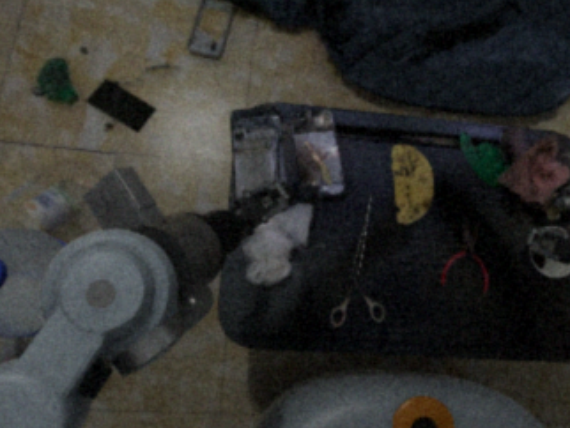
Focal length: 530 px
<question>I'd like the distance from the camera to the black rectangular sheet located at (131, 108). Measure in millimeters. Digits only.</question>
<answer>1136</answer>
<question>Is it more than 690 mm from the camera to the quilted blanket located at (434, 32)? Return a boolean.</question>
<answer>true</answer>
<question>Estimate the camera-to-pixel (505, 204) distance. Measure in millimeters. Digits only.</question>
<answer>866</answer>
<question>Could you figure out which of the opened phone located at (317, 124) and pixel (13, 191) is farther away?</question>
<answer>pixel (13, 191)</answer>
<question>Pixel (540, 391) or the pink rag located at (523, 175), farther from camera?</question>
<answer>pixel (540, 391)</answer>
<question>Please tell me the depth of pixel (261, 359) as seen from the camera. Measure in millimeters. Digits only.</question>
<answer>1054</answer>
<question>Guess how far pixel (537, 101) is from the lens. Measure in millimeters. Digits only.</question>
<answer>1149</answer>
